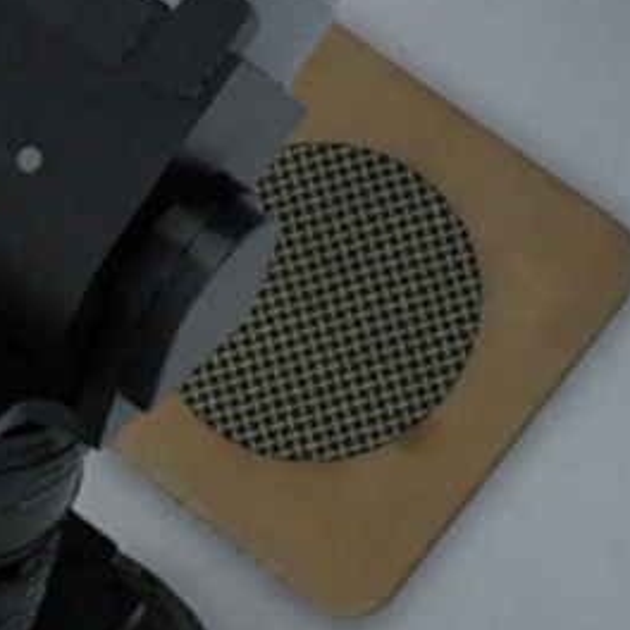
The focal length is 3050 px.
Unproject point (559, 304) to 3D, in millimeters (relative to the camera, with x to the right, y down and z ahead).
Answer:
(74, -3, 933)

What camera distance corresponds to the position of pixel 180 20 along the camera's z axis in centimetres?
50.9

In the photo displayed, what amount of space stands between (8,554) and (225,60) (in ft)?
0.454

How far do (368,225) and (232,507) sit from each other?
97mm

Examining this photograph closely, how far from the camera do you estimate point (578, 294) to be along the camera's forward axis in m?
0.933

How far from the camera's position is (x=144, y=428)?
0.935m

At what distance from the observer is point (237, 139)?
535 millimetres

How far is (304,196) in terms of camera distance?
94.8 cm

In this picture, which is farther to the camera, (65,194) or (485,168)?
(485,168)

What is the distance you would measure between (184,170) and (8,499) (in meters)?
0.097

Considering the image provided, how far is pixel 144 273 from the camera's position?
52.0 cm

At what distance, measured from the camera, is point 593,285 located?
934 millimetres

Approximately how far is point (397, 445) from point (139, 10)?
429 millimetres

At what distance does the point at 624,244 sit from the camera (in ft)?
3.070

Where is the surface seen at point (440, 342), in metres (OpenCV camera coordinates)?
(0.038, 0.008, 0.934)

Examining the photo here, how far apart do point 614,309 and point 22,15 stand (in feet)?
1.450

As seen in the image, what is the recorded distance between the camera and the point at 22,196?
0.514m

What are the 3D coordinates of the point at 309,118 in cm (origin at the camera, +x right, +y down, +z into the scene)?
(-0.2, -6.1, 95.4)

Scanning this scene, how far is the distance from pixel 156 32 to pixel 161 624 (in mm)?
409
